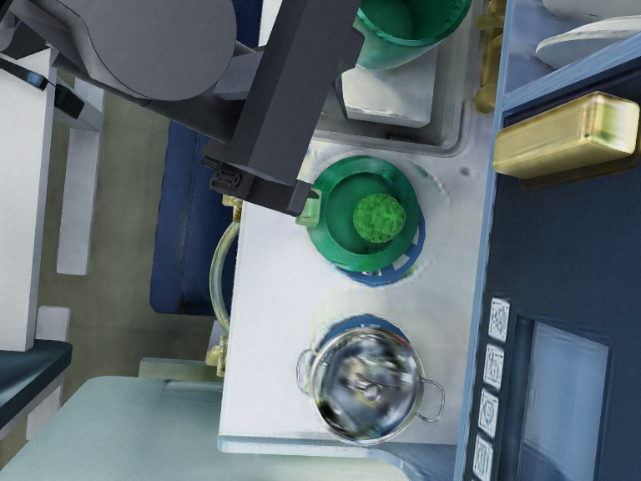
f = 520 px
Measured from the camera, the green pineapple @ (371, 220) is 418 millimeters away.
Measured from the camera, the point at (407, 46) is 380 millimeters away.
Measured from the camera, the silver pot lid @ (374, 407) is 440 millimeters away.
